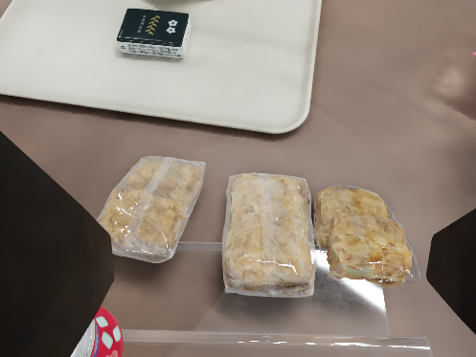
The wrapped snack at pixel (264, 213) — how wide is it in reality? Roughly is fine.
About 3 inches across.
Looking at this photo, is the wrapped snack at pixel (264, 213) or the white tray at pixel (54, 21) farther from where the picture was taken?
I'd go with the white tray.
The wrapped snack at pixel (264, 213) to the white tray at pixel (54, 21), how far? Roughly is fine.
They're about 15 inches apart.
